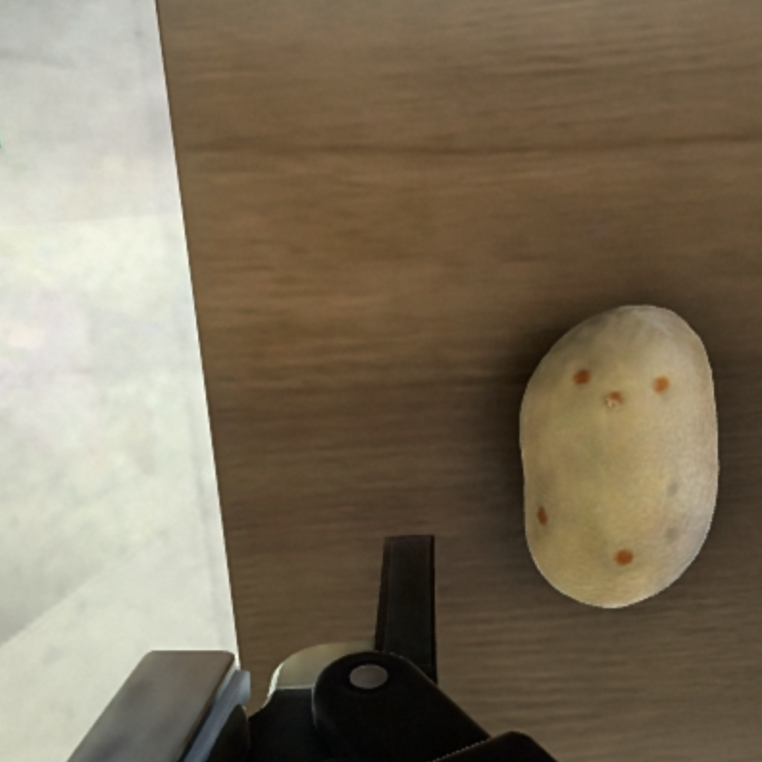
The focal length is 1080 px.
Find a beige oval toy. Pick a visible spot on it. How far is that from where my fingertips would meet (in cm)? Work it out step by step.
Where the fingertips would meet: at (642, 567), depth ≈ 16.8 cm
Beige oval toy: at (612, 387), depth ≈ 19.6 cm
Ahead = object depth - fingertip depth = 19.6 - 16.8 = 2.8 cm
Right of the fingertips ≈ -0.1 cm
Down from the fingertips ≈ -2.6 cm
Straight-line distance = √(ahead² + right² + down²) = √(2.8² + (-0.1)² + (-2.6)²) = 3.8 cm
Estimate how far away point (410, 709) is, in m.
0.109
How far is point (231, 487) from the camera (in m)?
0.232
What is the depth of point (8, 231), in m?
0.927
